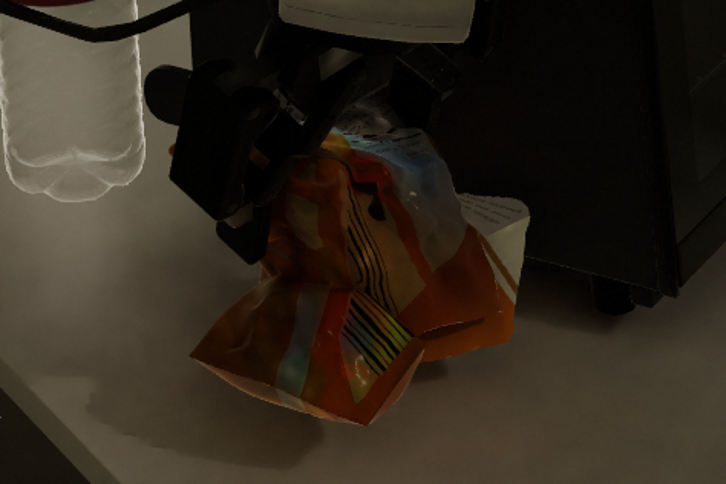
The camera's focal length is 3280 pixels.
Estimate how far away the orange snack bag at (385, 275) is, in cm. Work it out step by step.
Physical span ≈ 10.6 cm
Edges: (297, 410), (451, 178)
Apparent span = sqrt((451 - 297)^2 + (410 - 178)^2) = 278 px
Distance from the camera = focal length * physical span / apparent span = 3280 * 10.6 / 278 = 125.1 cm
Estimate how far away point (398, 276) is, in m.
1.24
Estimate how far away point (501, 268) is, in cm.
128.6
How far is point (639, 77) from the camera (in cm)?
126.9
